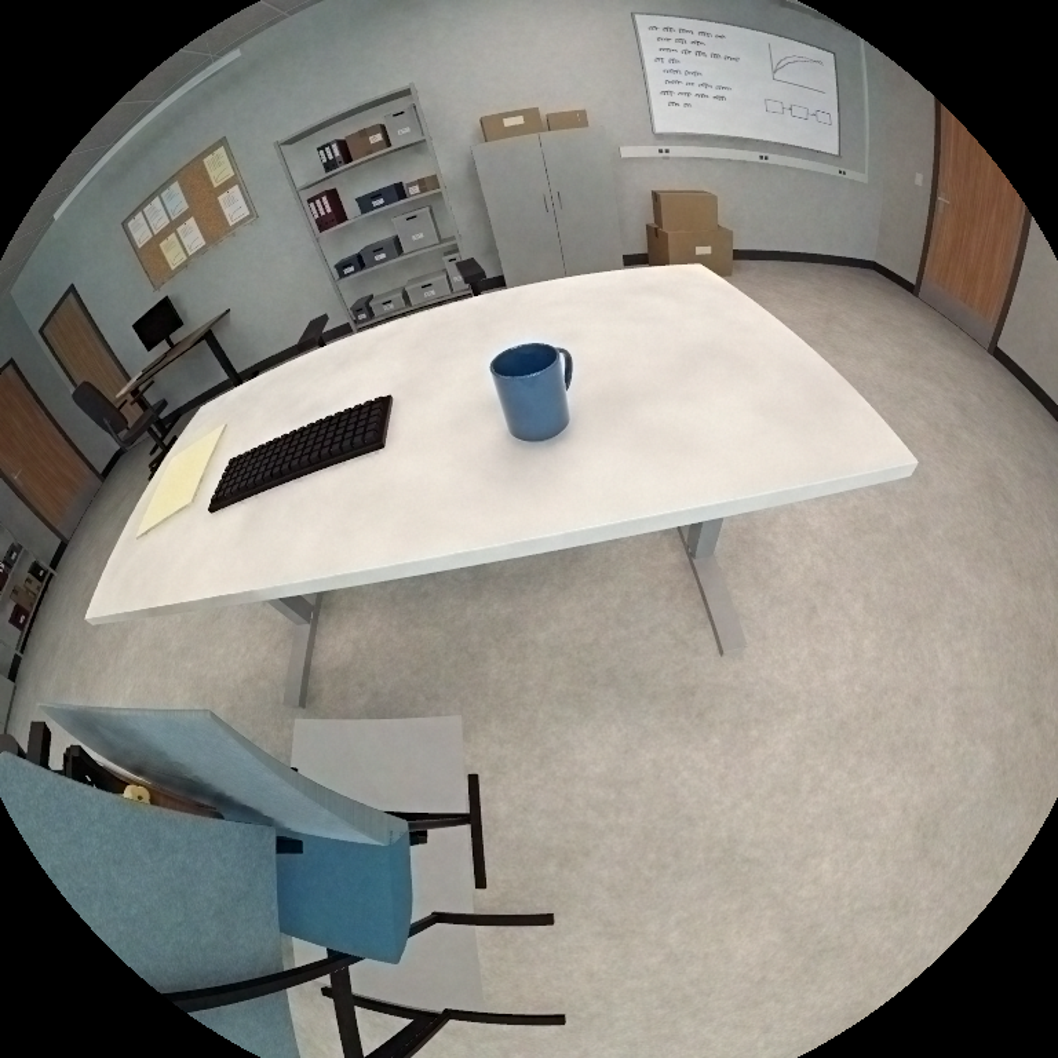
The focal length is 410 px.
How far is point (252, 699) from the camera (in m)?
1.110
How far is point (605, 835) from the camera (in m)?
0.743
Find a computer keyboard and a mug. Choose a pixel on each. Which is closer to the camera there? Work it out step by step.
Computer keyboard: at (371, 426), depth ≈ 54.9 cm
Mug: at (536, 415), depth ≈ 44.3 cm
Depths: 44.3 < 54.9
Answer: mug
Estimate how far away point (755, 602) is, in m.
1.015
